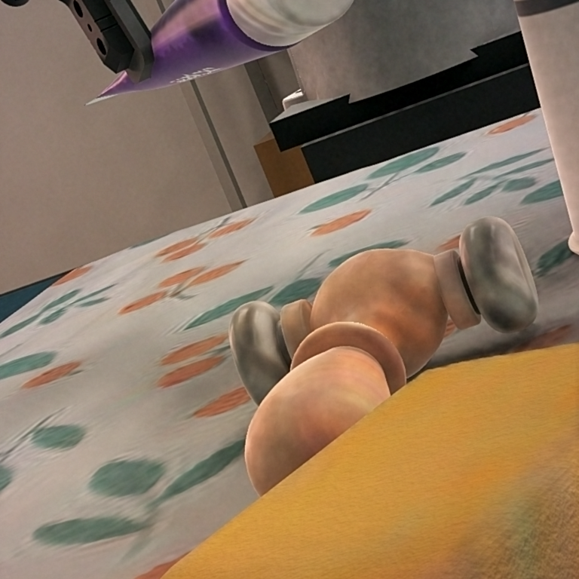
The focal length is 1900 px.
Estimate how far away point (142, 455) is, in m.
0.525
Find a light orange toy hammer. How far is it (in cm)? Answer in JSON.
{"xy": [363, 315], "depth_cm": 47.0}
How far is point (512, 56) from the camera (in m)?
1.001
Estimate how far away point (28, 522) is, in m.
0.506
